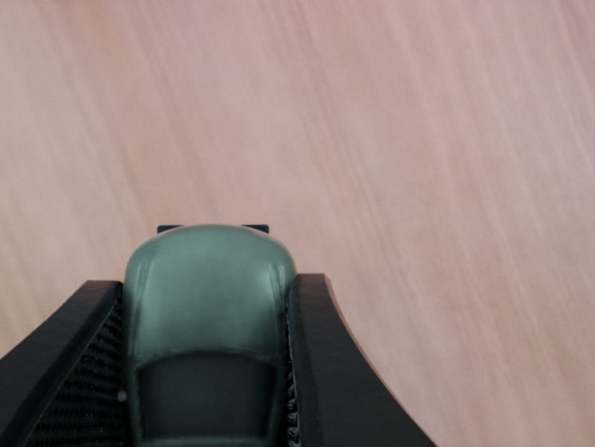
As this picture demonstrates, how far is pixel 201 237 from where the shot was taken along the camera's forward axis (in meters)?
0.10

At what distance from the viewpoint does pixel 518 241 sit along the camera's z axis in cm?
24.6

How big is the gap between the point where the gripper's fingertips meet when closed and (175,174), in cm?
13.7

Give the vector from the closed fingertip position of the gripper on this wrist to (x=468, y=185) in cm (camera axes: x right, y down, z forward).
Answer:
(7.2, -3.2, 13.1)

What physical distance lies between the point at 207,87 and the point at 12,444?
0.18m

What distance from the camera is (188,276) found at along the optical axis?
101mm

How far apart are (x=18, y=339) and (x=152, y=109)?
93 mm

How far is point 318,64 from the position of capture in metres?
0.24

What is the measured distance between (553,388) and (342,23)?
0.483 feet

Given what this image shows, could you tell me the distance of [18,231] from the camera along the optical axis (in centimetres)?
24.4

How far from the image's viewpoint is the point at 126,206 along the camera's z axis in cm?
24.3

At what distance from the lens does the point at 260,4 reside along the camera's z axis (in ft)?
0.78

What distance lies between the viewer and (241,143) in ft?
0.80

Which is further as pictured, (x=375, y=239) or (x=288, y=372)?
(x=375, y=239)

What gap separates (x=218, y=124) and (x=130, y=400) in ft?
0.51

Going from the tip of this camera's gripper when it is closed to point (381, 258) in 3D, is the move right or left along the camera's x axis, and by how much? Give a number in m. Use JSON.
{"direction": "right", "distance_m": 0.043}

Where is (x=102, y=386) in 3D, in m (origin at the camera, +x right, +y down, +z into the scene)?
(-0.026, 0.022, 0.096)

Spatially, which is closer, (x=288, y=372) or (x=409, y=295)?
(x=288, y=372)

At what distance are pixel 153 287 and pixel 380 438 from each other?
4.5 cm

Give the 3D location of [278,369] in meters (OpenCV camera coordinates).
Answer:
(-0.003, 0.021, 0.101)

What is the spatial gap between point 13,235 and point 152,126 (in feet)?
0.20

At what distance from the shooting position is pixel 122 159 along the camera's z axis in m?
0.24

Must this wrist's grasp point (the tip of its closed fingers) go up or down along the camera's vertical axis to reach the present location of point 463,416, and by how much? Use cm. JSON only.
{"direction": "down", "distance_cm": 5.0}

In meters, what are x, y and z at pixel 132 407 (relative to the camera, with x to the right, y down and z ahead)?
(-0.023, 0.026, 0.099)

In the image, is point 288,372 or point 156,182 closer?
point 288,372
